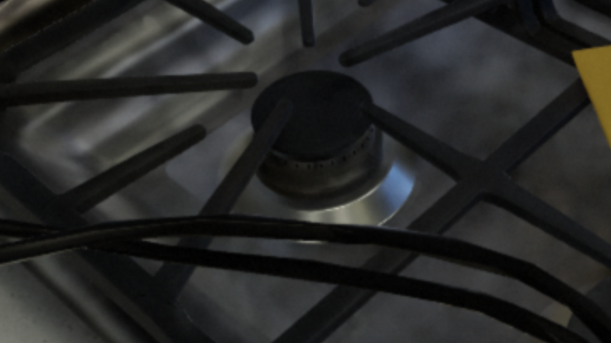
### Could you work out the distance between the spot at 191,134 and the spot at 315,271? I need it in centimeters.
26.5 cm

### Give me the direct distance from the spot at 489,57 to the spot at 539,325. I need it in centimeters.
43.5 cm

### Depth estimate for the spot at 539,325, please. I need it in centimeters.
22.2 cm

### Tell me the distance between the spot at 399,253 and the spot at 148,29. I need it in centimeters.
25.7 cm

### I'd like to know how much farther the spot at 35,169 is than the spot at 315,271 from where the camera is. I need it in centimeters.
29.3 cm

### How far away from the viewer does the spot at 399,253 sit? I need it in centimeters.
44.0 cm

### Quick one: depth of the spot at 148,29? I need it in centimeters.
62.5 cm

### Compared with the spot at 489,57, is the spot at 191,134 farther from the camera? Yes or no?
no

